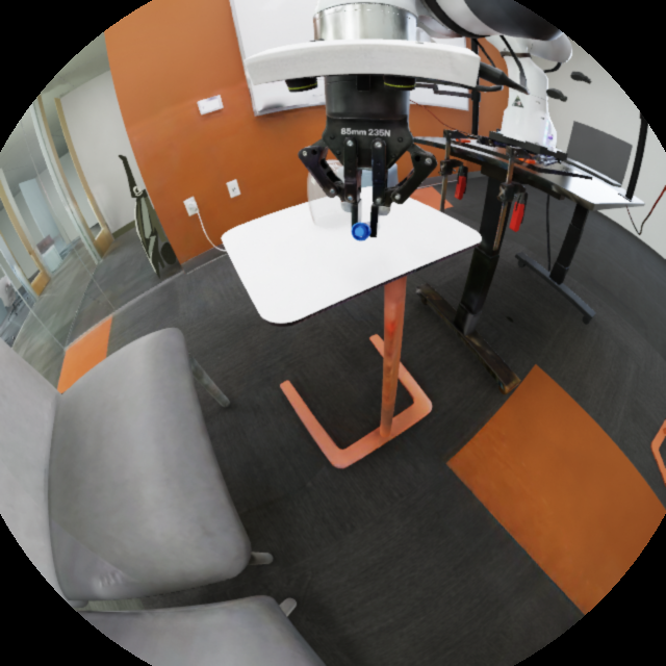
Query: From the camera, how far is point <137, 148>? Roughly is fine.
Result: It's roughly 96 cm from the lens.
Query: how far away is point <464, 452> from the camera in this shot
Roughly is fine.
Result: Roughly 71 cm.
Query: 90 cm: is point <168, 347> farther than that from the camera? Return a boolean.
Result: False
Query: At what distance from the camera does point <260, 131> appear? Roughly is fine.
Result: Close to 132 cm.
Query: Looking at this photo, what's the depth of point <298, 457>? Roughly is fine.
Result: Around 78 cm.
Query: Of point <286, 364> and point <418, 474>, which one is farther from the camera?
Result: Point <286, 364> lies farther out.
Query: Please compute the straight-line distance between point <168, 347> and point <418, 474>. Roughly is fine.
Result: roughly 80 cm
